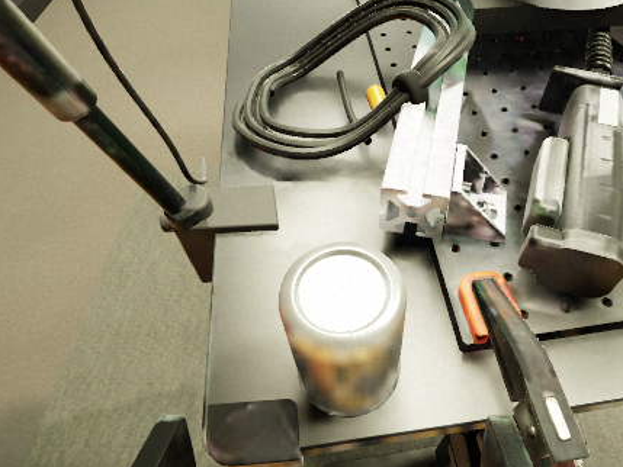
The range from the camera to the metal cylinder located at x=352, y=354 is 17 cm.
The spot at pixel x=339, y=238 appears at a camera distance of 30 cm.
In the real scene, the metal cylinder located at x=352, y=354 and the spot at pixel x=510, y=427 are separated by 7 cm, point to point.
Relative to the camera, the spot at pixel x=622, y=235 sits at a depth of 22 cm.
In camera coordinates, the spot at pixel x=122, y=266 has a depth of 145 cm.
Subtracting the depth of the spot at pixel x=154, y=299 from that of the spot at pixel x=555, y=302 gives -113 cm.
